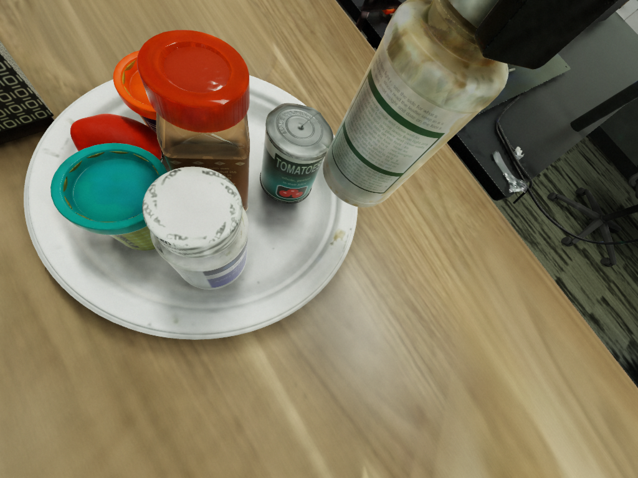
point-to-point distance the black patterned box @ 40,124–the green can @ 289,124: 18 cm.
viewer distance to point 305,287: 18 cm.
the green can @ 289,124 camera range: 16 cm.
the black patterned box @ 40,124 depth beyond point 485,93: 10 cm.
